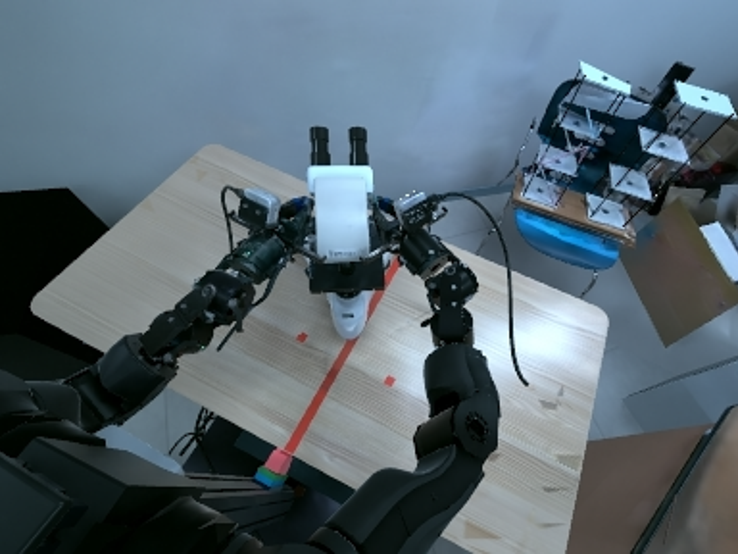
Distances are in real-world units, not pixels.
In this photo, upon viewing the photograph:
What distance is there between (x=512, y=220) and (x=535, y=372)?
52.30 inches

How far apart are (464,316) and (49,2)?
4.253ft

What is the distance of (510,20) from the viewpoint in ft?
3.939

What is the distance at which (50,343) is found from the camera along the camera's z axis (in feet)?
4.190

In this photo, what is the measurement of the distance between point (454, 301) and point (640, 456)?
909mm

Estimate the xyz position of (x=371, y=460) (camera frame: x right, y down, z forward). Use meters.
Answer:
(0.012, 0.355, 0.708)

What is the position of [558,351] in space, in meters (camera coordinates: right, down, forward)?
(0.448, 0.174, 0.804)

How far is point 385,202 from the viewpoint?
593mm

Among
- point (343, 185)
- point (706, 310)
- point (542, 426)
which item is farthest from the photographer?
point (706, 310)

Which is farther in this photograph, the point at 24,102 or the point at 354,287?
the point at 24,102

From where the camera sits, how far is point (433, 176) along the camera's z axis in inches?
71.15

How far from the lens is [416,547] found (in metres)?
0.280

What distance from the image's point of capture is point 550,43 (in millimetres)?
1293

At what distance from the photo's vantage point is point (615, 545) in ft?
2.295

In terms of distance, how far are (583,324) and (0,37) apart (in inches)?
65.31

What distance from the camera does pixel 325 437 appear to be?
73.1 centimetres

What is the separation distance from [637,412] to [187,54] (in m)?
2.067

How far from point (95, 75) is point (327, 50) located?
2.244 ft

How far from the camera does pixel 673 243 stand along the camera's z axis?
1584mm

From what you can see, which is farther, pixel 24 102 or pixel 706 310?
pixel 706 310

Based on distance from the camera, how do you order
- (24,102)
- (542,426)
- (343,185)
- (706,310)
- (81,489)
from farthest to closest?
(706,310) → (24,102) → (542,426) → (343,185) → (81,489)

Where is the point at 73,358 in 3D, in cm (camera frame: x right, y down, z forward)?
(-98.7, 27.9, 137.6)

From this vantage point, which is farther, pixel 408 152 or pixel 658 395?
pixel 408 152
